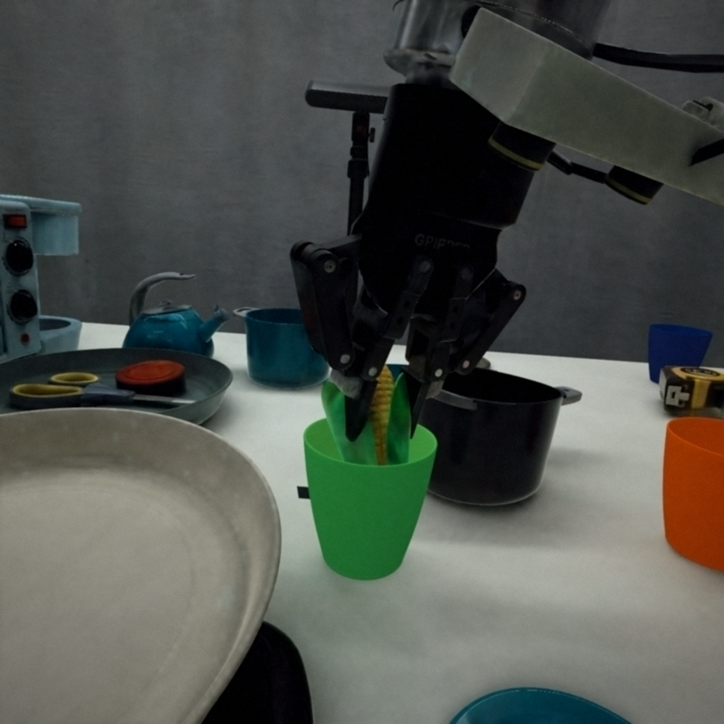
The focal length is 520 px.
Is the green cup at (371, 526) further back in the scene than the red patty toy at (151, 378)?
No
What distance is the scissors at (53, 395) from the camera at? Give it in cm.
About 51.1 centimeters.
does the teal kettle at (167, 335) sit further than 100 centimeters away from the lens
No
